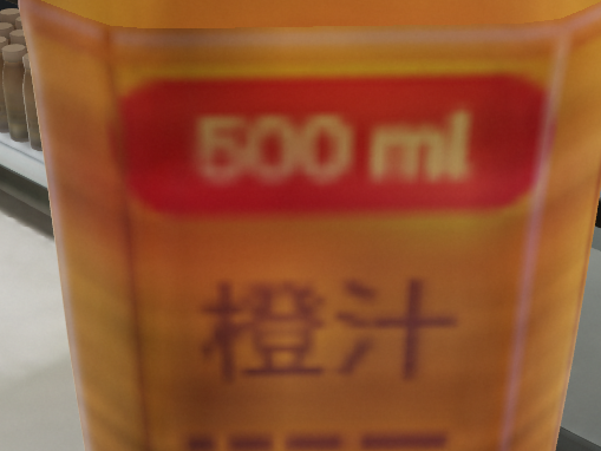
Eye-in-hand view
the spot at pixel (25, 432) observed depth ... 140.6 cm
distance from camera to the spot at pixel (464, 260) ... 10.6 cm
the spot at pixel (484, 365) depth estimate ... 11.3 cm
